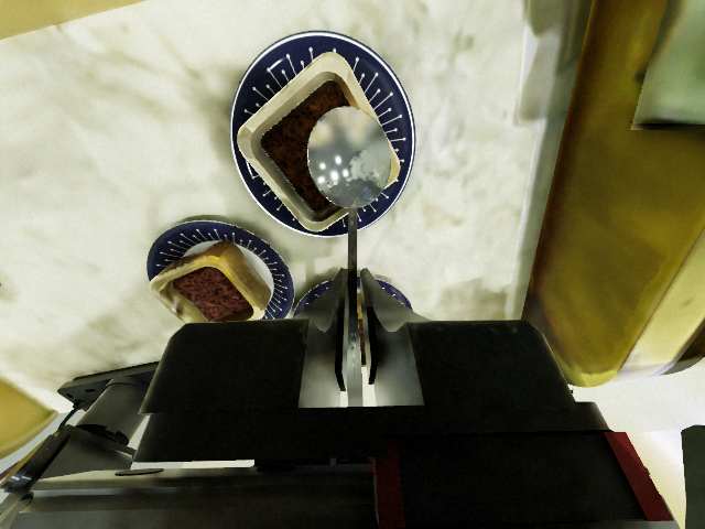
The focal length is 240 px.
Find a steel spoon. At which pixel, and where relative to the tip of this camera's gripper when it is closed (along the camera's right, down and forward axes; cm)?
(344, 161), offset (-0.5, -5.9, -1.1)

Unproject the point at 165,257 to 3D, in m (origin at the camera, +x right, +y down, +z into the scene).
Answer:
(-0.191, -0.007, 0.244)

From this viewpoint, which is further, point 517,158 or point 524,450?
point 517,158

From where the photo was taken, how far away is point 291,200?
18.7 centimetres

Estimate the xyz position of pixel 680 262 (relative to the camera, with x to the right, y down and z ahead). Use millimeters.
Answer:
(208, -1, 152)

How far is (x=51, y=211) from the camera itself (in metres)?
0.230

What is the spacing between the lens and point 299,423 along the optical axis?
29 millimetres

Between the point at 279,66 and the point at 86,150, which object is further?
the point at 86,150

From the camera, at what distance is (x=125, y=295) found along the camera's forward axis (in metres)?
0.282

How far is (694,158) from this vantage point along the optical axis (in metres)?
0.137

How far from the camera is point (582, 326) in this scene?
233mm

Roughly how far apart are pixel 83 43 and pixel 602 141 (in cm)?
39.3

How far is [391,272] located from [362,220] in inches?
3.20

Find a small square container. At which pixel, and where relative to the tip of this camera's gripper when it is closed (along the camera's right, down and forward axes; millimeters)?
[224,268], offset (-117, 2, 71)

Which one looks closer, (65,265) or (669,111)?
(669,111)

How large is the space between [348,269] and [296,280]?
0.503 feet

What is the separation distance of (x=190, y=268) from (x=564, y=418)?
0.253 meters

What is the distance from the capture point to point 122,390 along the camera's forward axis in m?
0.312

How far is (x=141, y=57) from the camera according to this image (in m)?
0.177
